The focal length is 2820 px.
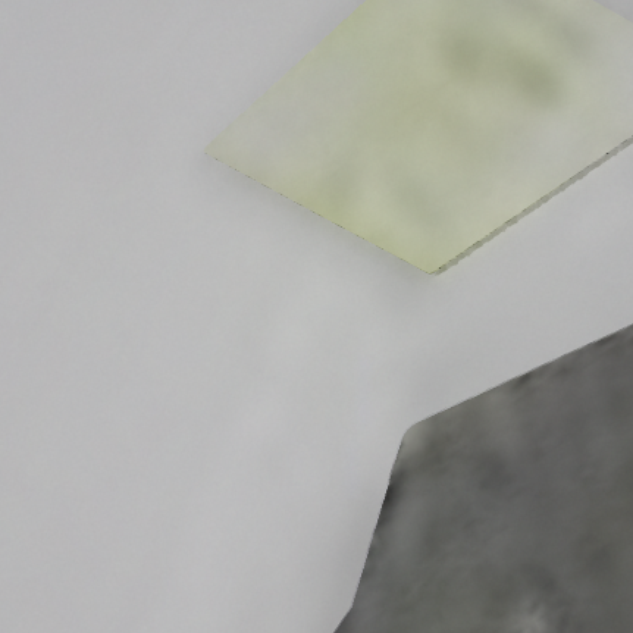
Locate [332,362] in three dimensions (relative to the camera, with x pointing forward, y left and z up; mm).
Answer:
(581, -3, -9)

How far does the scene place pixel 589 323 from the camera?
551 millimetres

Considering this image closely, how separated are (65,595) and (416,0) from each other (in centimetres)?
15.1

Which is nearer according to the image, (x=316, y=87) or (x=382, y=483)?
(x=382, y=483)

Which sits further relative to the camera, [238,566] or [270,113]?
[270,113]

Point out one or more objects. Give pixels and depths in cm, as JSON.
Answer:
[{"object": "pale yellow note", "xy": [381, 96], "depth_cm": 60.9}]

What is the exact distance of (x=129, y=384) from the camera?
608 mm

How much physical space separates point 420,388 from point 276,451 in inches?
1.33

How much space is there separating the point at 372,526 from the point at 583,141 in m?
0.090

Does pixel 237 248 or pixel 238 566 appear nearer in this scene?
pixel 238 566

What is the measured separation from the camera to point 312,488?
1.858ft

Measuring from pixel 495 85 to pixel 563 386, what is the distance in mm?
94

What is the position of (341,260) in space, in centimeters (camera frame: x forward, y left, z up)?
(59.4, -0.5, 1.2)

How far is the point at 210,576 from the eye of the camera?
569 millimetres

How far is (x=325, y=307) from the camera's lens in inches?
23.20

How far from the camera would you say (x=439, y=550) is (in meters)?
0.518

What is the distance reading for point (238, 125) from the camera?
627 mm

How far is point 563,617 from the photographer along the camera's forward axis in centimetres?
49.6
